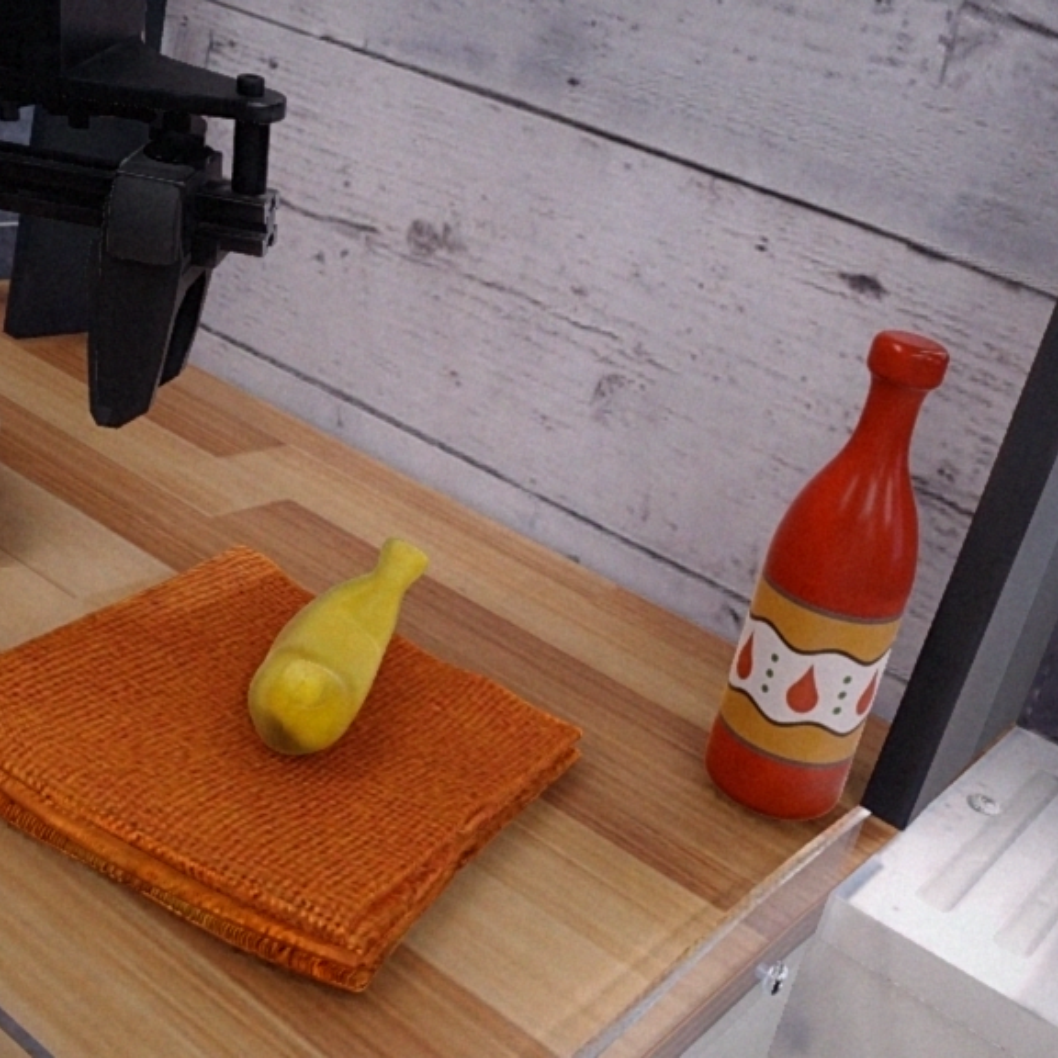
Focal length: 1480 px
Seen from the camera, the red sauce bottle seen at (803, 675) lies at a depth of 31.9 centimeters.
End to end, the red sauce bottle seen at (803, 675) spans about 11.1 centimeters.
The physical width of the yellow banana seen at (292, 717) comes out to 2.1 centimeters.
The z-distance from the camera to the orange towel seen at (346, 847) is 27.0 centimeters.
